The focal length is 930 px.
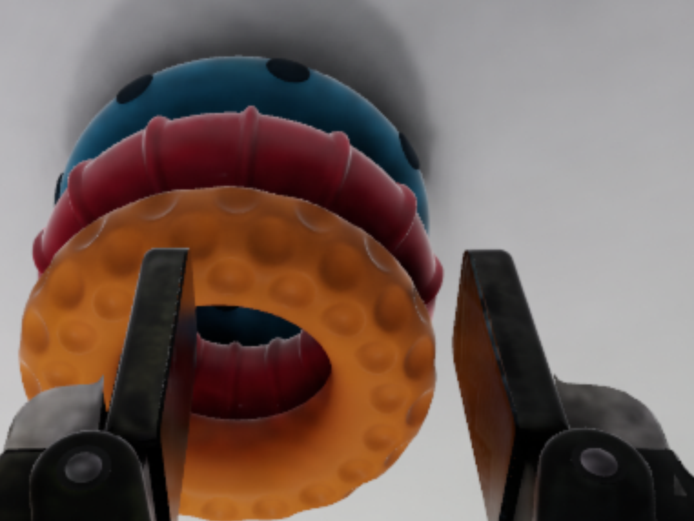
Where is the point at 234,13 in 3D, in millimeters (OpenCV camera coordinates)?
(-27, -60, 222)

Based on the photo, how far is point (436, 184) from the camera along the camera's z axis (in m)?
0.254

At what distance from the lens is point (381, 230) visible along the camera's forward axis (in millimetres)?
198

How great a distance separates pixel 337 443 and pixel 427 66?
0.312 feet

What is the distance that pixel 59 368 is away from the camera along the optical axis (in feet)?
0.615

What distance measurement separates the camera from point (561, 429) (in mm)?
113

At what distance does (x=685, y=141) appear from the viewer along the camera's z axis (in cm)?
24.8

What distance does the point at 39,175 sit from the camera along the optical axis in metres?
0.249

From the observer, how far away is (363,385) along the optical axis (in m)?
0.190

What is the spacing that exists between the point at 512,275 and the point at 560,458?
36 mm

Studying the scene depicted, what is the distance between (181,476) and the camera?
0.427 ft

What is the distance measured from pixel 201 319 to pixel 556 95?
110mm

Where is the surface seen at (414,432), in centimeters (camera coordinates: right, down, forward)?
(1.4, 3.6, 20.3)

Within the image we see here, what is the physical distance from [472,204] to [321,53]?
62 mm

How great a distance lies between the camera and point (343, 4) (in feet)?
0.728

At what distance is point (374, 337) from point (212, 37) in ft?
0.299

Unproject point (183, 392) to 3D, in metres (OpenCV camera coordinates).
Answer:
(-0.023, 0.018, 0.131)
